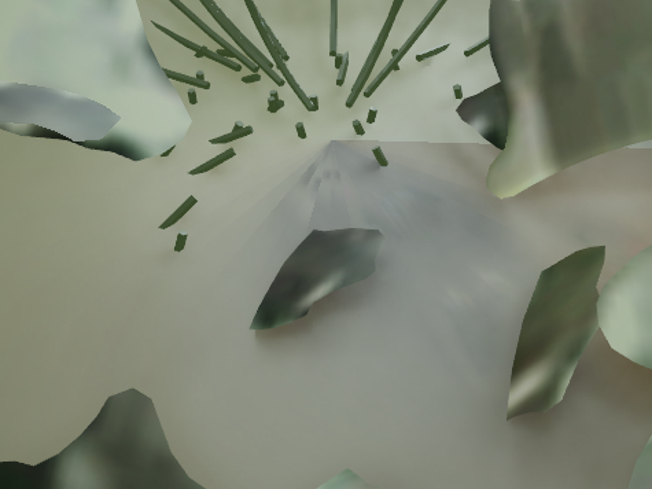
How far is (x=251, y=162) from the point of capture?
0.132 metres

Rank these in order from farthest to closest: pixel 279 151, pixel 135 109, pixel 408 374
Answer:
pixel 279 151 > pixel 408 374 > pixel 135 109

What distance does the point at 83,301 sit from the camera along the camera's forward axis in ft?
0.368

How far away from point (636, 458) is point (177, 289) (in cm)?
6.0

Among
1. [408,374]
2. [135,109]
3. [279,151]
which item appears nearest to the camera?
[135,109]

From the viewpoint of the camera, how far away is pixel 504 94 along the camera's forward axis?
0.132 m

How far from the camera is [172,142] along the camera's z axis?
8.0cm

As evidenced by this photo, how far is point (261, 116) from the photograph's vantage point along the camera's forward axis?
0.140m

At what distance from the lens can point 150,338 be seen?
10.8 cm

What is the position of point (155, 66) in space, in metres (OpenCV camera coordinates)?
(-0.016, -0.017, 0.083)

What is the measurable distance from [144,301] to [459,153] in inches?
2.13

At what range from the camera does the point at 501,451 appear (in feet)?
0.321

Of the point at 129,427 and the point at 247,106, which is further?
the point at 247,106

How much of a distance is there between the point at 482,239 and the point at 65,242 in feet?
0.191

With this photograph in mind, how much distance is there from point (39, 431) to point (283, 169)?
5.3cm

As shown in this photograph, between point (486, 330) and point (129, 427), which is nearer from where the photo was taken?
point (129, 427)

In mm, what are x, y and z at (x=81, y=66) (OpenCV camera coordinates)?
(-24, -17, 83)

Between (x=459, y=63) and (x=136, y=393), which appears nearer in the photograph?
(x=136, y=393)

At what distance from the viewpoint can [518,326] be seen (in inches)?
4.35

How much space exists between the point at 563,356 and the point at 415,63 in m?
0.069

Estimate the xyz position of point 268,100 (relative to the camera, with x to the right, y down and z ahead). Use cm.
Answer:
(-0.9, -2.3, 13.9)

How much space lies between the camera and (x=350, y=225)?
0.123m
